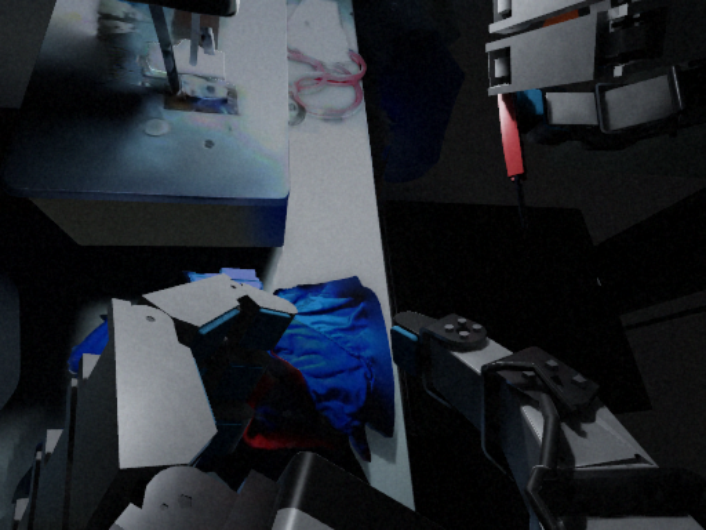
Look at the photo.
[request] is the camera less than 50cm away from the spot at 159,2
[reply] Yes
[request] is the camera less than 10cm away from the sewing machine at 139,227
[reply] No
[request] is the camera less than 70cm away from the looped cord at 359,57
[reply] Yes
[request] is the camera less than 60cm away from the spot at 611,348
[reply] No
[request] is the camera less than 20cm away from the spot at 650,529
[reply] Yes
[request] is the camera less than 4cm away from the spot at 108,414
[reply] No
